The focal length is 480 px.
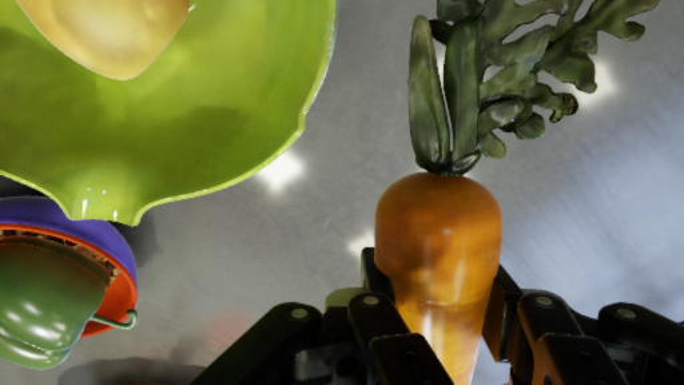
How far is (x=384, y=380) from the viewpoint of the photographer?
0.09 m

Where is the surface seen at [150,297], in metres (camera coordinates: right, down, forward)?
(-0.177, 0.097, 0.443)

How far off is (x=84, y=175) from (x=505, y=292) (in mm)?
208

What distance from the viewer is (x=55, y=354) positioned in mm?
322

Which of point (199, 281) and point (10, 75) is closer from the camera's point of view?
point (10, 75)

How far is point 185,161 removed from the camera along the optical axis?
0.825 feet

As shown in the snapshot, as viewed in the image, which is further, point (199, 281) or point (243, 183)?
point (199, 281)

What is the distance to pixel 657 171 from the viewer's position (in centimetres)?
39.3

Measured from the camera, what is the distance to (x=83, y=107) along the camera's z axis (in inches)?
10.02

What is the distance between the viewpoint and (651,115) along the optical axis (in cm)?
35.0

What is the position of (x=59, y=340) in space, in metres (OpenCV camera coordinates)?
(-0.185, 0.097, 0.314)

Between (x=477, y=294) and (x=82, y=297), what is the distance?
0.28 m

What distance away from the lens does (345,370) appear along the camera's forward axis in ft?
0.39

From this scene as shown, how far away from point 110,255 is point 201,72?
0.485 feet

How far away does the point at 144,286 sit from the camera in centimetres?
43.1

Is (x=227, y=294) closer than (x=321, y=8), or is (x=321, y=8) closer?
(x=321, y=8)

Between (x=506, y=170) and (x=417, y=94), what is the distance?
10.46 inches
